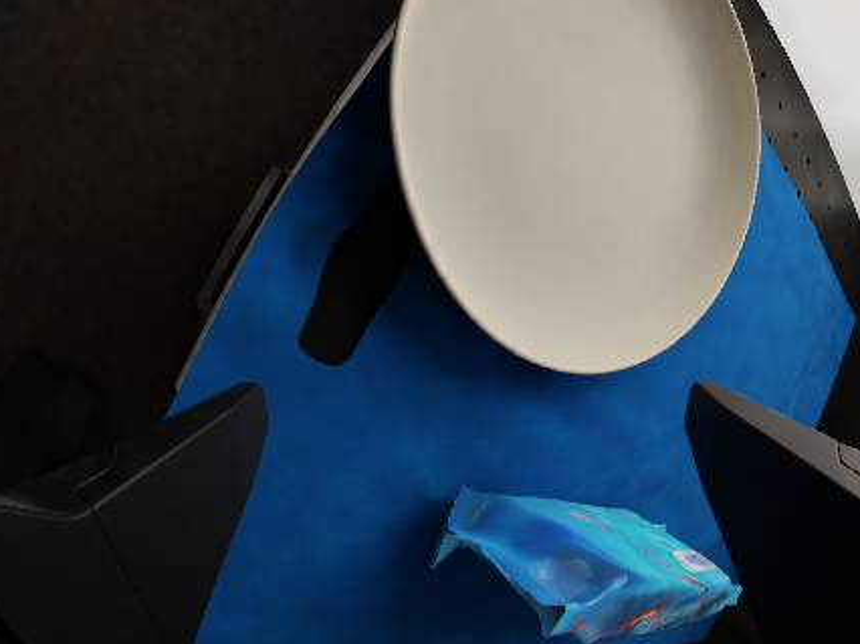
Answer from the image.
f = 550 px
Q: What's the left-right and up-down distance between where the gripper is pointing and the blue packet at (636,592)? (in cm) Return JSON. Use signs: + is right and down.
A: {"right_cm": 6, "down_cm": 10}
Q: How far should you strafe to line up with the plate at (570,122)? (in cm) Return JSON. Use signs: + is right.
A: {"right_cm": 4}
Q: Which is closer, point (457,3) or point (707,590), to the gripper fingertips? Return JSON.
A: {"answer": "point (457,3)"}
